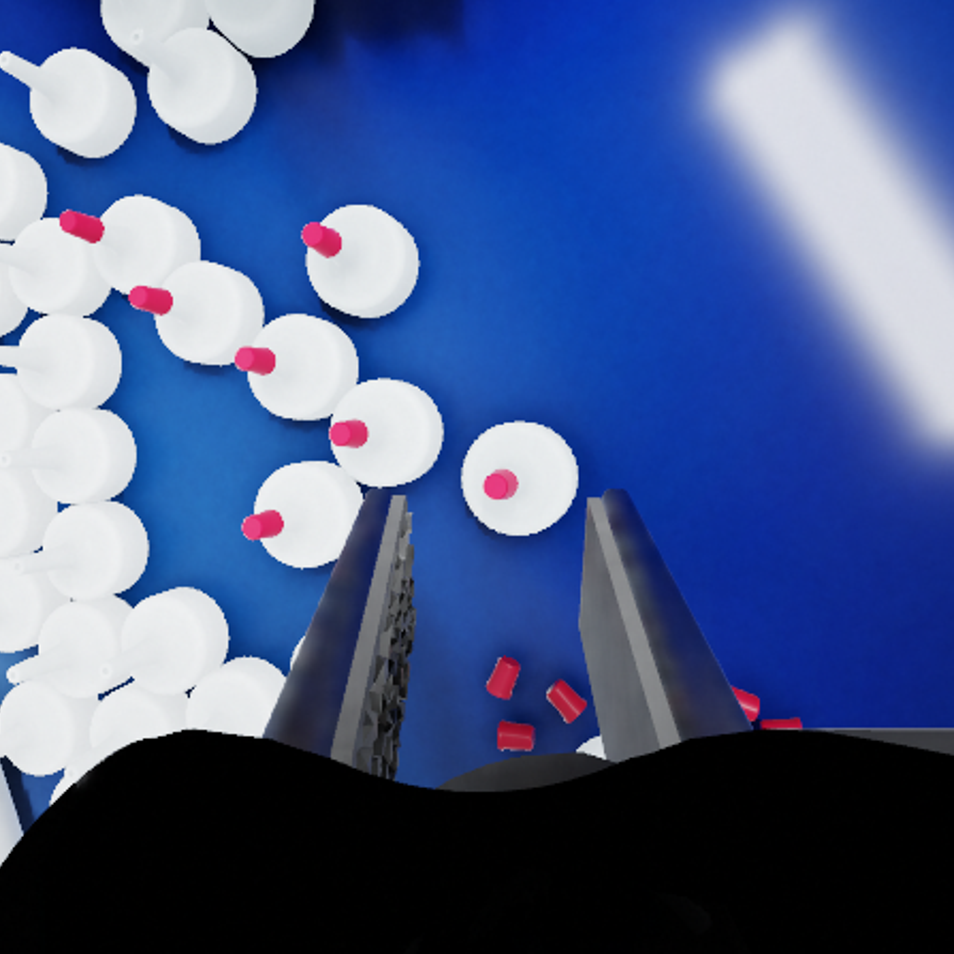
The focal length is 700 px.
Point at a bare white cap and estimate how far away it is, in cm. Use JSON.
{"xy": [197, 58], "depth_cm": 22.4}
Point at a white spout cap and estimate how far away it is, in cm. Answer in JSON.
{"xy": [71, 114], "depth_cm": 23.7}
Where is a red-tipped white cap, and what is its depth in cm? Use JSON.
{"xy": [150, 240], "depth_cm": 23.0}
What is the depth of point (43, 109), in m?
0.241
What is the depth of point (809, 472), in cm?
19.6
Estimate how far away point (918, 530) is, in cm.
18.9
